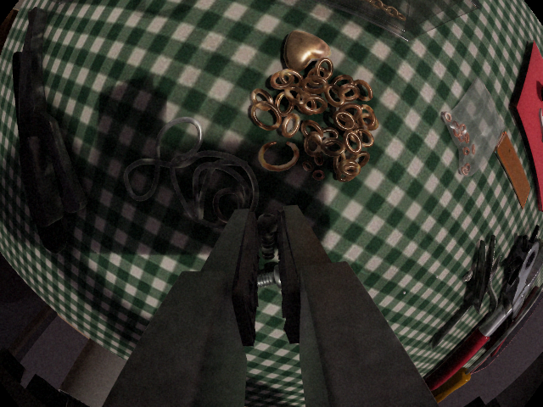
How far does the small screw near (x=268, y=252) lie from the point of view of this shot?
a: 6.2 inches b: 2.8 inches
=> b
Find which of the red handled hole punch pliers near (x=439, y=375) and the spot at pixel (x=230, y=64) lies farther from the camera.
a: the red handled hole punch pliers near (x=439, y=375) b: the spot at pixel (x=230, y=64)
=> a
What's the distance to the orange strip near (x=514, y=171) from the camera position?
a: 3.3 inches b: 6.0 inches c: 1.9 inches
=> a
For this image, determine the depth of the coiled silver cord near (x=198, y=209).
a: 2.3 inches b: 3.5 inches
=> b
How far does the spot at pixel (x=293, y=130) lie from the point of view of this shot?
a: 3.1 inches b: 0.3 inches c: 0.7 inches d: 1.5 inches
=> a
